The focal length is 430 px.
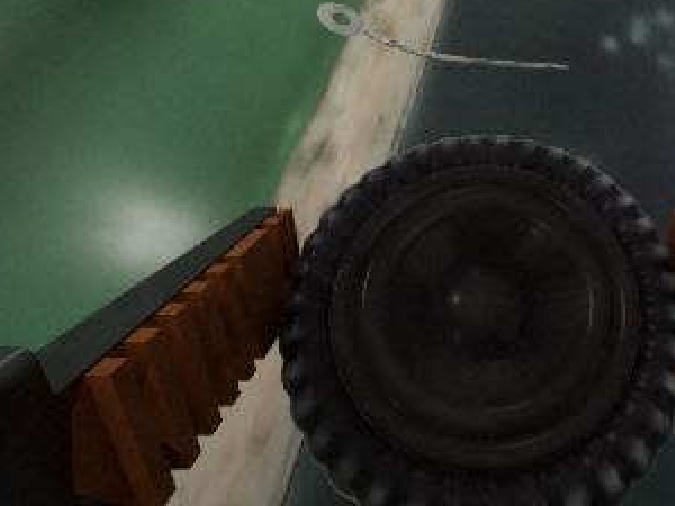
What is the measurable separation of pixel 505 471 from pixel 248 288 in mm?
39

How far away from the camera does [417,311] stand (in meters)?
0.067

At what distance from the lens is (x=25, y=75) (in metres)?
0.318

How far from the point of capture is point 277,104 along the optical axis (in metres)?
0.255

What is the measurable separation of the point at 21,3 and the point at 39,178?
0.161 meters

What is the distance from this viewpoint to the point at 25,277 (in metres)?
0.251

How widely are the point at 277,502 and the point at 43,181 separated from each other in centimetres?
20.8

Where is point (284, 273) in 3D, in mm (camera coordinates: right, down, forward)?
(-5, 3, 72)

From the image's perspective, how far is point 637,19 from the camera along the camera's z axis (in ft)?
0.586

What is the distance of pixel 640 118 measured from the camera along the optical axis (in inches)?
6.22

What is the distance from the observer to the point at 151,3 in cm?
32.3

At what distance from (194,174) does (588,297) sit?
22.5cm

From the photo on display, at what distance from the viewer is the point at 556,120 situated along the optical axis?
0.172 m

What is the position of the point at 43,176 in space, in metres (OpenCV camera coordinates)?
(-0.134, -0.043, 0.277)

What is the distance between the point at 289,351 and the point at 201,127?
8.77 inches

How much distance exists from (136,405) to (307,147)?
16.9 cm

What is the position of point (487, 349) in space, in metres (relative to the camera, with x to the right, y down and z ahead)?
(0.023, 0.015, 0.062)

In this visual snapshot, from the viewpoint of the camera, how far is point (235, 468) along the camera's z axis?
0.526 feet
